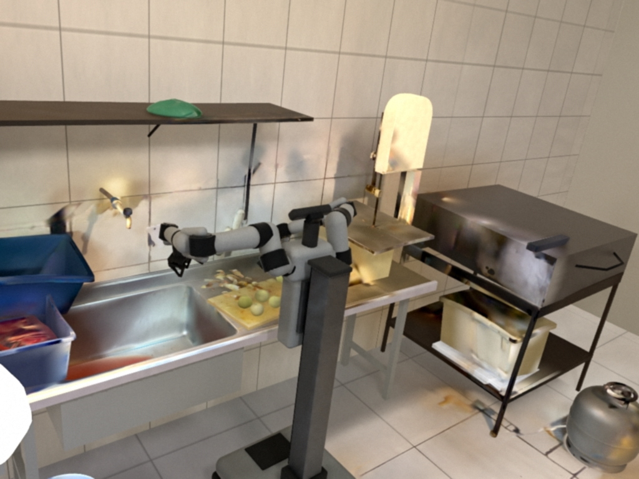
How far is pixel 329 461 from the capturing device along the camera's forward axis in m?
2.435

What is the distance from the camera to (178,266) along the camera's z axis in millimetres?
2106

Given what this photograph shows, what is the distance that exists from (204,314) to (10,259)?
802 millimetres

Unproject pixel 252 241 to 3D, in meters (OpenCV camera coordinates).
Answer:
(-0.228, 0.005, 1.843)

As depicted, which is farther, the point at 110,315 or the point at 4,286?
the point at 110,315

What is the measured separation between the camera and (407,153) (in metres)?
2.525

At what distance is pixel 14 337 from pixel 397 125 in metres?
1.712

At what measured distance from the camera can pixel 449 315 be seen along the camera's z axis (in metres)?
3.172

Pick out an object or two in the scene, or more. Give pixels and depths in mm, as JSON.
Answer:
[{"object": "grey gas cylinder", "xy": [598, 435], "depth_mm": 2764}]

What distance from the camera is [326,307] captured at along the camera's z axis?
1908mm

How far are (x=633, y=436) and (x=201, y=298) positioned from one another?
224.6cm

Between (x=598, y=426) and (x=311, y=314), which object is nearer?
(x=311, y=314)

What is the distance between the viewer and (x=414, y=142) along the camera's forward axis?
2.526 metres

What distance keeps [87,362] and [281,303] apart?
93.5cm

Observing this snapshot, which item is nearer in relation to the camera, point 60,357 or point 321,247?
point 60,357

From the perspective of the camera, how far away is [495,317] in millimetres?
3345

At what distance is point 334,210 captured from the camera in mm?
2076

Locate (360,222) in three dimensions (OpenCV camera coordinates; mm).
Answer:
(202, -85, 2674)
